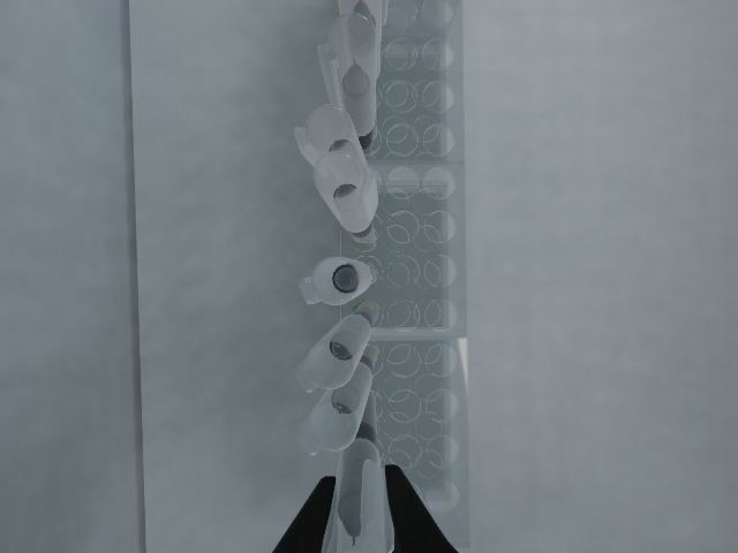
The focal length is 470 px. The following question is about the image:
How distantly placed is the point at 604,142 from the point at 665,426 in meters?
0.150

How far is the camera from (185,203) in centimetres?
23.8

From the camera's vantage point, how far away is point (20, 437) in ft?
0.488

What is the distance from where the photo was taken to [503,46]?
0.806 ft

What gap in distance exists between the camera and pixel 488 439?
0.236 m

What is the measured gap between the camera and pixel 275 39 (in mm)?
243

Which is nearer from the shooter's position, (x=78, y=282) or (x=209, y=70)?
(x=78, y=282)

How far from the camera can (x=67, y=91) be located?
0.186 meters

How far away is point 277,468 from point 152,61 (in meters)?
0.217

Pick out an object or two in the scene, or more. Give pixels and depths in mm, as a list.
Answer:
- standing pen [331,350]: 96 mm

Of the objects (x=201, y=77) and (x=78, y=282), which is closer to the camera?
(x=78, y=282)

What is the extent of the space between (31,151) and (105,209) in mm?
51

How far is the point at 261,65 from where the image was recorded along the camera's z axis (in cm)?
24.2

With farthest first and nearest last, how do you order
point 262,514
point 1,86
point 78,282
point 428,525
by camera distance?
point 262,514, point 78,282, point 1,86, point 428,525

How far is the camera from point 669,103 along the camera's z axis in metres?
0.246

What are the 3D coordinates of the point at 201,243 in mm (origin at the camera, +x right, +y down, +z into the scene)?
(-85, -17, 237)

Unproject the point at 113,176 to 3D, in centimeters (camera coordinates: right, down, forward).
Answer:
(-12.1, -4.7, 22.1)

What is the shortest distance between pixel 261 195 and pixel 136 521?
17.0cm
